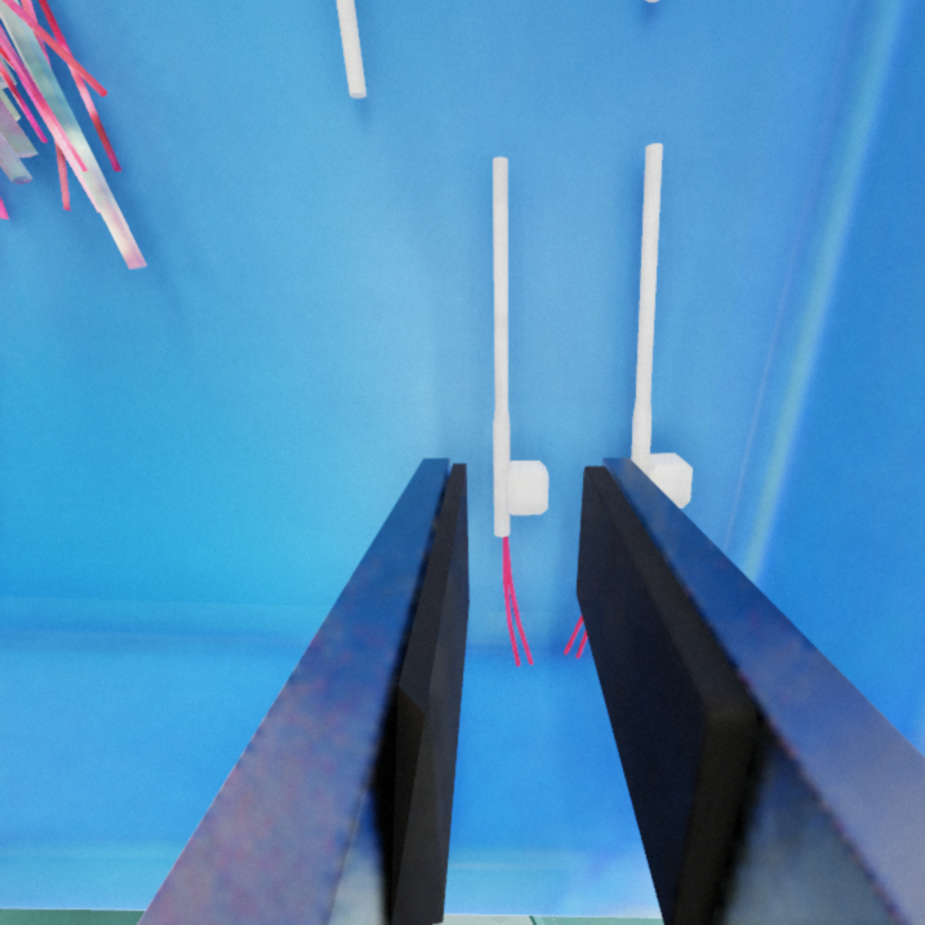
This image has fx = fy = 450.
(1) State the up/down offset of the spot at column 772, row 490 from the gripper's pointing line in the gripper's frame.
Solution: Looks like 0.2cm up.
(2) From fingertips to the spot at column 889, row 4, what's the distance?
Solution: 8.7cm from the fingertips.
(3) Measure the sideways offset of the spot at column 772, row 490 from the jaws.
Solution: Close to 4.5cm to the right.
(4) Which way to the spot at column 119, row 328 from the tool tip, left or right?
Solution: It's left for the spot at column 119, row 328.
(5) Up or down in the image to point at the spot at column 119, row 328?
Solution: I'd say up.
